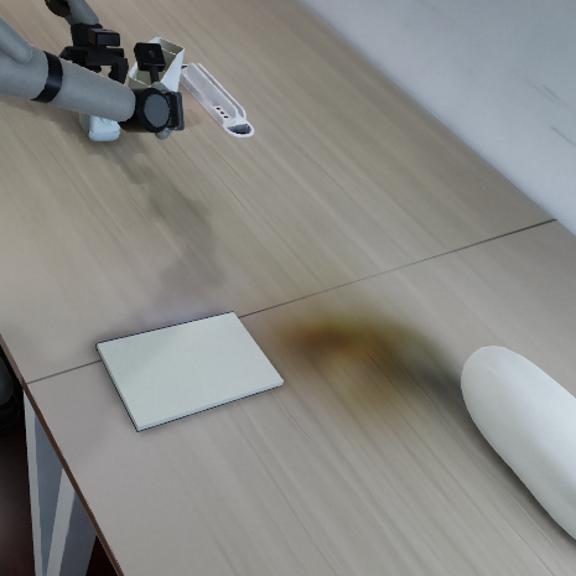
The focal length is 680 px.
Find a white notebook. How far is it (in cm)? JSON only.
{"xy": [149, 388], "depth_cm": 90.5}
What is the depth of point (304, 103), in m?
1.64
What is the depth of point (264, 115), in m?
1.54
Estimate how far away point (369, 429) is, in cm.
99.0
